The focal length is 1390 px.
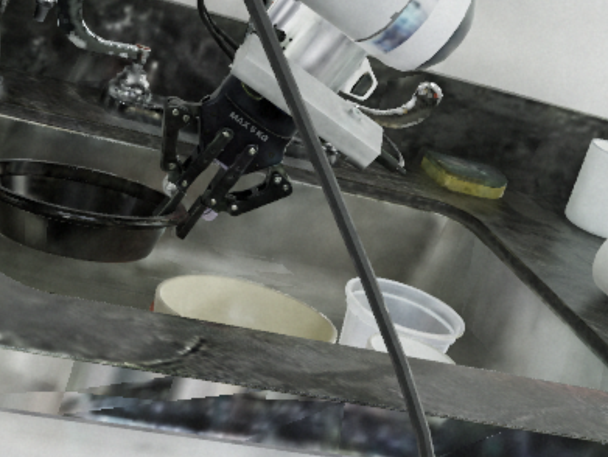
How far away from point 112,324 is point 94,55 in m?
0.547

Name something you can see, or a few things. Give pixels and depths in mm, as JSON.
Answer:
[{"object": "tap handle", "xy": [73, 22], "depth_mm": 1265}, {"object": "round black container", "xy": [115, 205], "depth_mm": 1244}]

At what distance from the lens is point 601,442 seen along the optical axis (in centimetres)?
96.7

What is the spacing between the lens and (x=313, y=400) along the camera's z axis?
2.893ft

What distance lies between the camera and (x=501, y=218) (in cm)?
143.0

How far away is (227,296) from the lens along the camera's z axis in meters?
1.184

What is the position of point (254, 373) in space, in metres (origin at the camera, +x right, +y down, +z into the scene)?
(-0.032, 0.092, 0.882)

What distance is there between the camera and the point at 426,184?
1.459m

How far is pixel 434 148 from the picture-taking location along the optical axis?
1.524m

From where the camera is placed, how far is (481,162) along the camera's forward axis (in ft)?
5.080

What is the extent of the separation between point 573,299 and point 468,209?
0.204 meters

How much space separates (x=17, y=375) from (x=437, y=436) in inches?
11.13

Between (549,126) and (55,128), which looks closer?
(55,128)

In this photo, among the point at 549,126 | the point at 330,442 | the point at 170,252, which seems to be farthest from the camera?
the point at 549,126

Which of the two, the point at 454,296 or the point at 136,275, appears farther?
the point at 454,296

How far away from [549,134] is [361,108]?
274 millimetres

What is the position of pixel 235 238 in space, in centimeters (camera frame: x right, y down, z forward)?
(-6.7, 1.0, 136.6)

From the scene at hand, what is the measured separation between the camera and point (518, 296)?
51.25 inches
